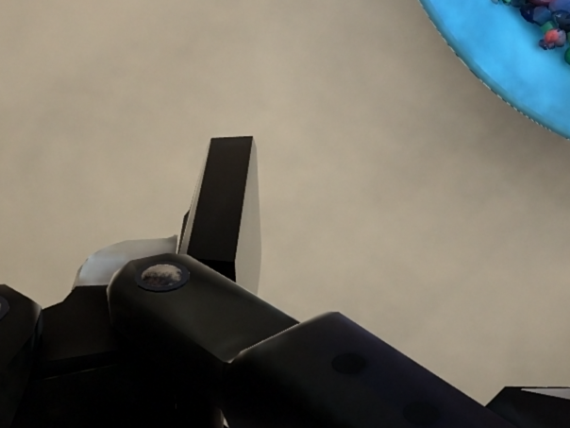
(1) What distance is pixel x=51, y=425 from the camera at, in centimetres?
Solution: 11.3 cm
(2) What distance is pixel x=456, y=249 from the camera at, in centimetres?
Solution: 35.4 cm
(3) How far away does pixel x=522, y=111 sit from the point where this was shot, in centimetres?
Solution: 25.6 cm
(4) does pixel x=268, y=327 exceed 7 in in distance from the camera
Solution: no
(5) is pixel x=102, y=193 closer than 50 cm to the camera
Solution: yes
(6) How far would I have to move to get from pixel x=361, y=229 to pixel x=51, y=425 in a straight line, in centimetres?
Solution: 24.5 cm
